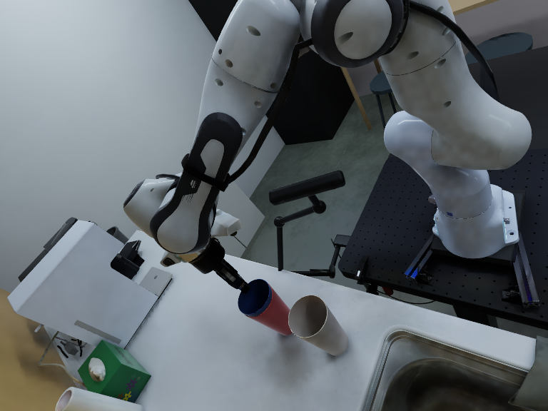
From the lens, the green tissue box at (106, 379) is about 34.8 inches away.
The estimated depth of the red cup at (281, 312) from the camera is 29.0 inches.
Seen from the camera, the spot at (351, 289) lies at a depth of 30.9 inches.
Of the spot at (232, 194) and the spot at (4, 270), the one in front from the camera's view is the spot at (4, 270).
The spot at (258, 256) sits 93.1 inches from the camera.
